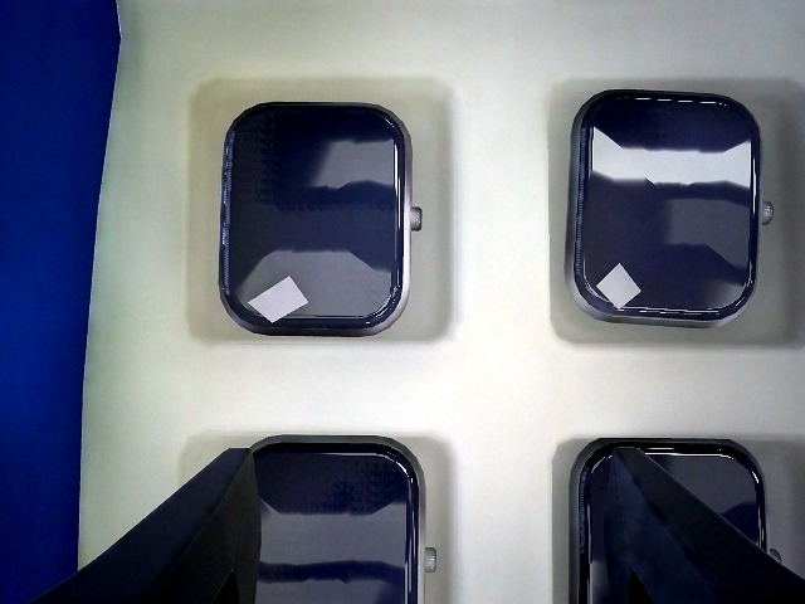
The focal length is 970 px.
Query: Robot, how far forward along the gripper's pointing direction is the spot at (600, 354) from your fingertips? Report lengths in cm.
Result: about 7.4 centimeters
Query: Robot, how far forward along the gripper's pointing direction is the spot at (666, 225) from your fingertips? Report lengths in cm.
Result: about 9.1 centimeters
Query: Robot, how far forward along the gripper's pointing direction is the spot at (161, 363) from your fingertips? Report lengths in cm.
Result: about 7.2 centimeters
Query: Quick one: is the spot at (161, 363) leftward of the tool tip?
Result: yes
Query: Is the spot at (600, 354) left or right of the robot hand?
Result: right
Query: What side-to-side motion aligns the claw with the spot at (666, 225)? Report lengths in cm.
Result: 4.9 centimeters right
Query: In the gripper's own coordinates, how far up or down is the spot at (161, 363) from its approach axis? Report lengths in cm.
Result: 3.2 centimeters down
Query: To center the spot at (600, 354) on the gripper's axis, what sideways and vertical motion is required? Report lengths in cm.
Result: 3.5 centimeters right; 2.9 centimeters down
